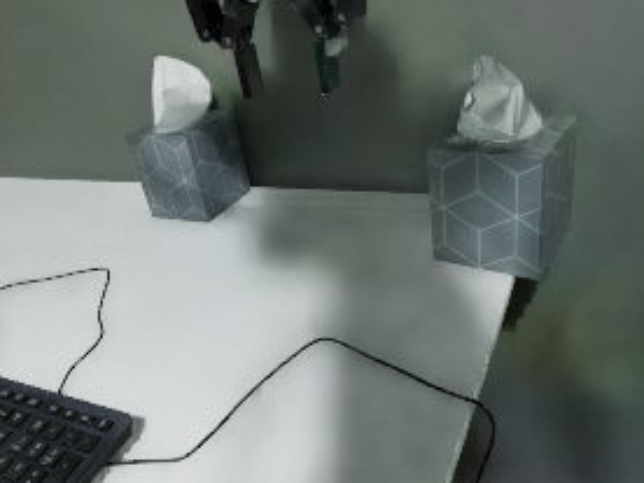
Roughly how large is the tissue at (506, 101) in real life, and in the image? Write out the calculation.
True size ≈ 6.3 cm
Endpoints: (496, 139), (515, 72)
Apparent size = √((515 − 496)² + (139 − 72)²) = 70 px
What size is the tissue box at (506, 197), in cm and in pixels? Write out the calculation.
True size ≈ 14.9 cm
Endpoints: (429, 197), (571, 197)
Apparent size = 571 − 429 = 142 px
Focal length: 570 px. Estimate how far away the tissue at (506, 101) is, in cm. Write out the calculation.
Distance from the camera = focal length × true size ÷ apparent size = 570 × 6.3 ÷ 70 = 51.3 cm
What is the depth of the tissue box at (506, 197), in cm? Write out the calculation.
Distance from the camera = focal length × true size ÷ apparent size = 570 × 14.9 ÷ 142 = 59.8 cm
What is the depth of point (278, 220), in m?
0.787
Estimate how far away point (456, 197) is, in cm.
57.3
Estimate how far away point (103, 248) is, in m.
0.803
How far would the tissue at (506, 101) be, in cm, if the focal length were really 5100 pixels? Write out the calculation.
Distance from the camera = focal length × true size ÷ apparent size = 5100 × 6.3 ÷ 70 = 459.0 cm
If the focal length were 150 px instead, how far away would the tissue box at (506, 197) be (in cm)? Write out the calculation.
Distance from the camera = focal length × true size ÷ apparent size = 150 × 14.9 ÷ 142 = 15.7 cm
